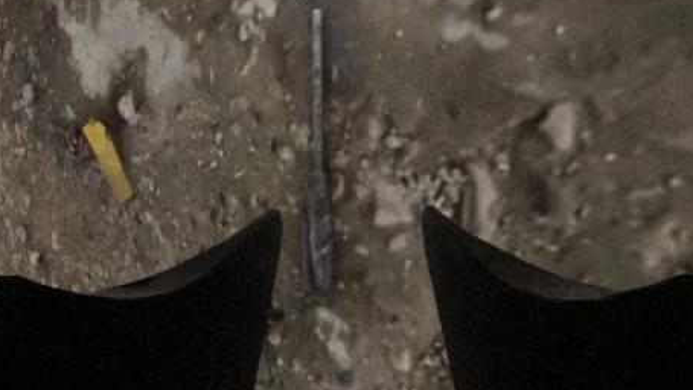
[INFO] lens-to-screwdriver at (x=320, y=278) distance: 32.5 centimetres
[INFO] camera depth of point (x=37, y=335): 4.2 centimetres
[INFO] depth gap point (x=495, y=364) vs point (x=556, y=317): 2.6 centimetres
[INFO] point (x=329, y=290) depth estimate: 33.4 centimetres
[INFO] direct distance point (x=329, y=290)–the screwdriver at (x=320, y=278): 1.7 centimetres
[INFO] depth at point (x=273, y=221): 14.0 centimetres
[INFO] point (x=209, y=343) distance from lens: 8.8 centimetres
